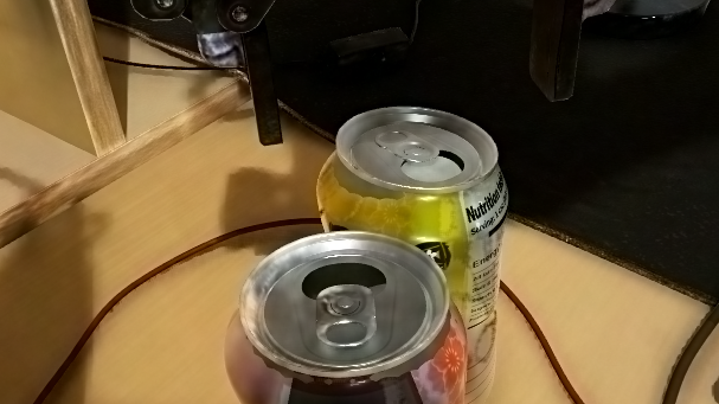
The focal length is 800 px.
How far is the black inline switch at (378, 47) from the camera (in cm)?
54.0
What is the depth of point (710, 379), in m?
0.340
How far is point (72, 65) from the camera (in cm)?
40.8
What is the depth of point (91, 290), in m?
0.386
